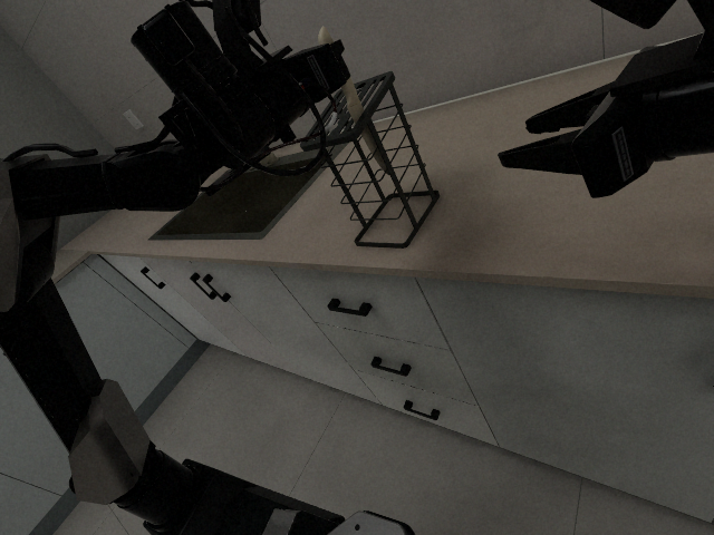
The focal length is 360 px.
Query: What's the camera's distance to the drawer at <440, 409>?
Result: Approximately 94.5 centimetres
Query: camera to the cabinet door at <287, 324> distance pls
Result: Approximately 104.3 centimetres
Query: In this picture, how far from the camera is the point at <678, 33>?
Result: Approximately 63.9 centimetres
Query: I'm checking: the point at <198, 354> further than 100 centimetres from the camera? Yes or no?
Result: Yes
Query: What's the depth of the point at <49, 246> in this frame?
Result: Approximately 37.9 centimetres
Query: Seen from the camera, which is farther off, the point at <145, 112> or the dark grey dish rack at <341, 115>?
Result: The point at <145, 112>
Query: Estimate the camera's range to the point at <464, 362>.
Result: Approximately 69.1 centimetres
